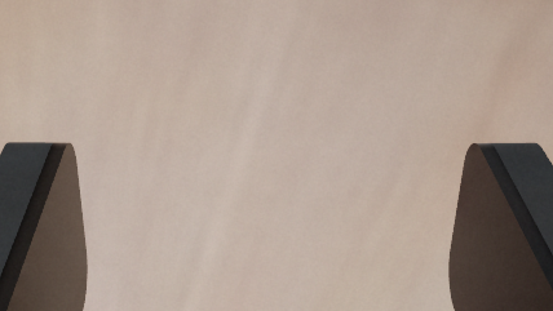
How far is the point at (525,32) from where the picture was taken in cm? Tell me briefly.
Answer:
About 32.4 cm from the camera.
What's the depth to the point at (12,17) in cm? Tell me briefly.
Answer:
31.8 cm from the camera.
Camera-to-point at (393,307) range in cm? Answer in a sentence.
Answer:
The point at (393,307) sits about 42.1 cm away.
What's the spatial distance between the point at (525,32) and the point at (12,17) in cm? Tell me briefly.
Answer:
Roughly 18.4 cm.
Which is further into the scene, the point at (74,218) or the point at (51,83)? Tell me briefly.
Answer:
The point at (51,83), by depth.
